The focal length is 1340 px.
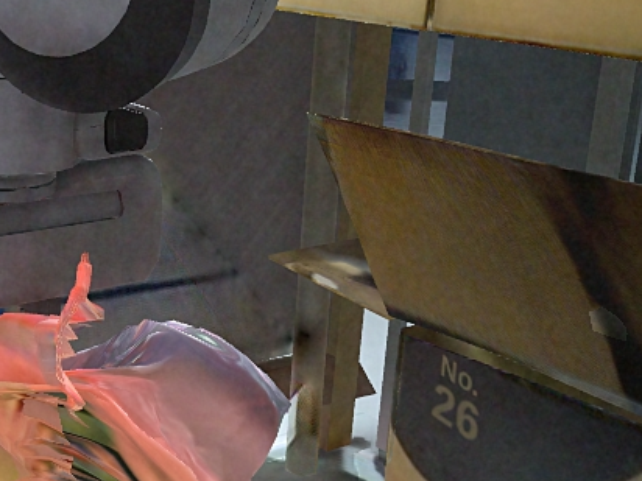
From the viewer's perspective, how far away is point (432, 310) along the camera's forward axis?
46.07 inches

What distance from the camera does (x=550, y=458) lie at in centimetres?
115.0

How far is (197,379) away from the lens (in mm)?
704

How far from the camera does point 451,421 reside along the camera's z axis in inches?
48.30

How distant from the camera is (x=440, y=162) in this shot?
1023mm

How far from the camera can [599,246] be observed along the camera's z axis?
3.150 ft

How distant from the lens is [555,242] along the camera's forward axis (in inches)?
39.14
